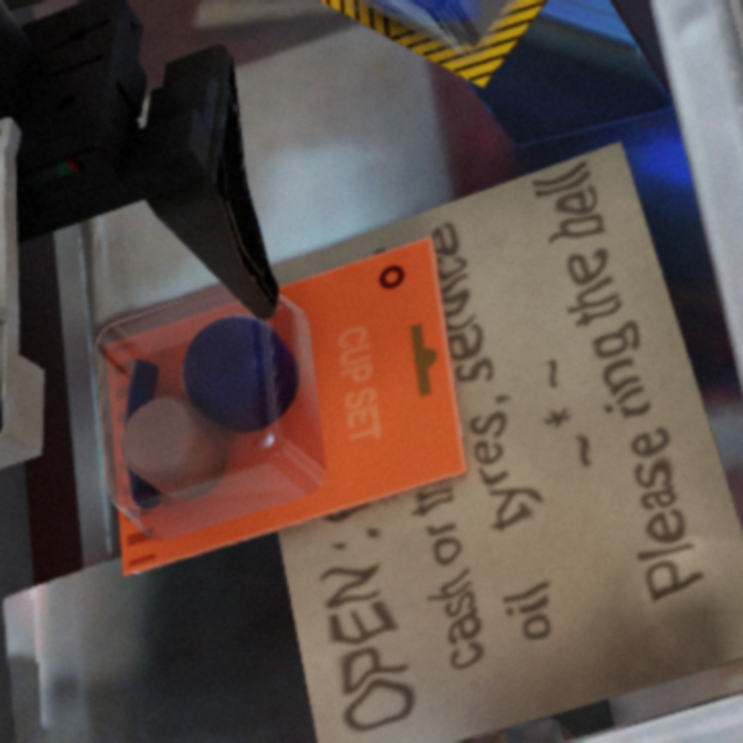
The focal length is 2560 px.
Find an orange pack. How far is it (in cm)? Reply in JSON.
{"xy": [339, 422], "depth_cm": 81.0}
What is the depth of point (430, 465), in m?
0.790
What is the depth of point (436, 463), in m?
0.789
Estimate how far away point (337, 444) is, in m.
0.806
